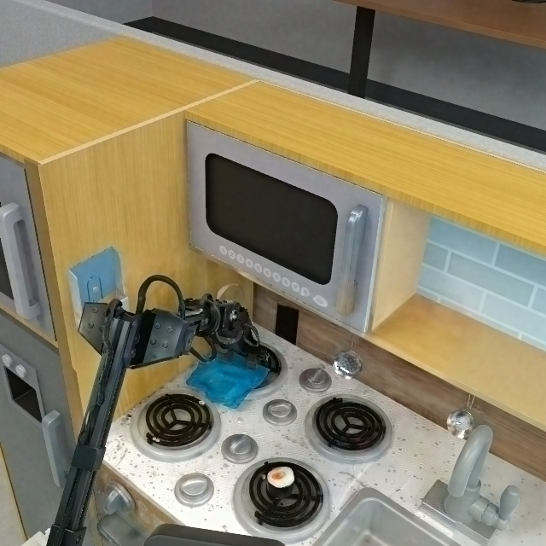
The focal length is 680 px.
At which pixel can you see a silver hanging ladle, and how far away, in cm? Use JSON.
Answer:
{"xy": [464, 427], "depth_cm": 98.2}

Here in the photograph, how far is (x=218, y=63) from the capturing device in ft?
3.778

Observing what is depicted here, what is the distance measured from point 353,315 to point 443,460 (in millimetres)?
305

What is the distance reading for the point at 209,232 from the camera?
0.976 meters

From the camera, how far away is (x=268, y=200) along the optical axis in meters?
0.882

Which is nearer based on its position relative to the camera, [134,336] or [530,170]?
[134,336]

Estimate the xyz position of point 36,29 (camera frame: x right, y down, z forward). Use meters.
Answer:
(-0.495, -0.509, 1.430)

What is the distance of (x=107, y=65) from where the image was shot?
1.025m

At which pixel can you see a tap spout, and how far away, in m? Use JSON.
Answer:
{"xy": [468, 471], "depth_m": 0.785}

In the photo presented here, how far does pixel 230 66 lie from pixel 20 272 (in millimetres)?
509

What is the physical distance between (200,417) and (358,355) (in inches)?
10.27

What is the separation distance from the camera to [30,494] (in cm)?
128.9

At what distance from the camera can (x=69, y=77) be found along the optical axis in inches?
38.45

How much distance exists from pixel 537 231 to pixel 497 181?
0.107 m

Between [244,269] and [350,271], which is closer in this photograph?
[350,271]

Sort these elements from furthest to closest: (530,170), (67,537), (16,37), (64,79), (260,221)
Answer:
(16,37)
(64,79)
(260,221)
(530,170)
(67,537)

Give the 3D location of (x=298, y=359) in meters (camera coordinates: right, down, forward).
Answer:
(0.043, 0.149, 1.175)

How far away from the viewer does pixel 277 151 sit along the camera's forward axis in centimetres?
82.4

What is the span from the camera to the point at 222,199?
0.938 m

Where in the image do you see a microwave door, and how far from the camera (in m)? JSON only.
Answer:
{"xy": [250, 211], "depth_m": 0.913}

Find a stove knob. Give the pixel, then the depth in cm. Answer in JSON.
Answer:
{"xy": [196, 485], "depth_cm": 93.8}

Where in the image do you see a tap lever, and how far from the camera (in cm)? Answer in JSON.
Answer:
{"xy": [511, 502], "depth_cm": 84.7}
